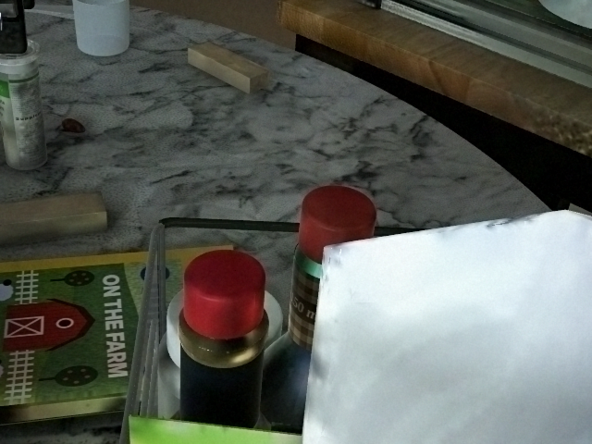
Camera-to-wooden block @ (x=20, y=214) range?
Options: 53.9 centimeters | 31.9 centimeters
53.9 centimeters
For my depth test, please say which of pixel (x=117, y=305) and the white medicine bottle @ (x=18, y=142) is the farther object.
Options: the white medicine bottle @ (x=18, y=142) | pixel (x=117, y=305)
the white medicine bottle @ (x=18, y=142)
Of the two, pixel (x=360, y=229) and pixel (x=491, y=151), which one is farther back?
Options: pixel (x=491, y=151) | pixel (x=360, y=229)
pixel (x=491, y=151)
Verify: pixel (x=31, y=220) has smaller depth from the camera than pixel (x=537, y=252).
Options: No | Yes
No
